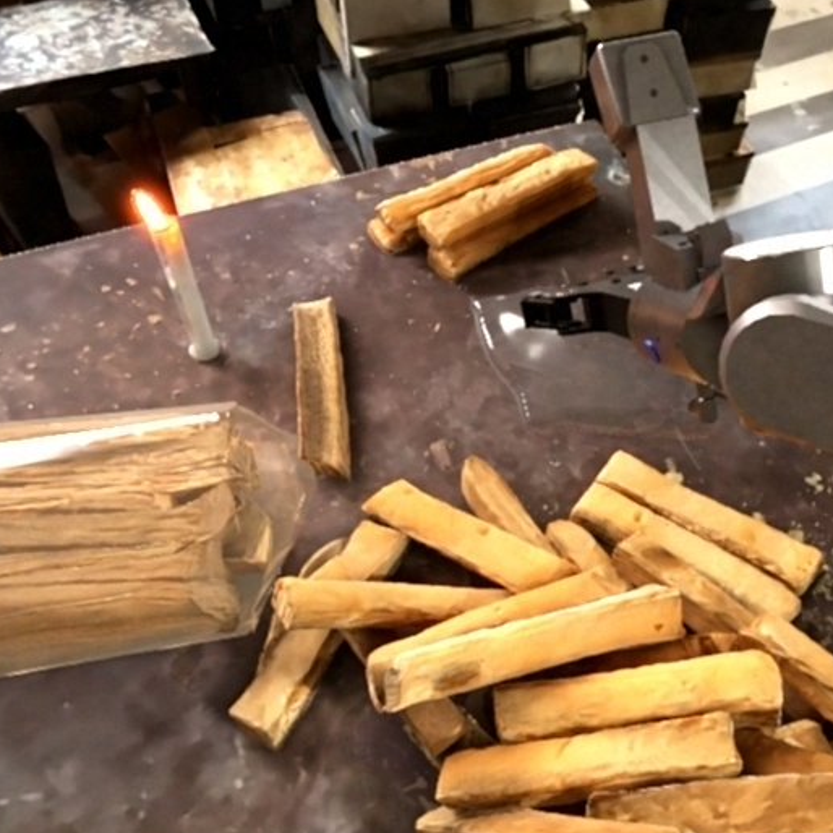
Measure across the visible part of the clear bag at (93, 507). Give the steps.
Physical size ~ 18.0 cm
Edges: (85, 415), (107, 657)
Size in pixels = sqrt((107 - 85)**2 + (657 - 415)**2) = 243 px
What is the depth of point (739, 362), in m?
0.420
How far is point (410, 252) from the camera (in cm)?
94.9
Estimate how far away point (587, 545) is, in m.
0.748
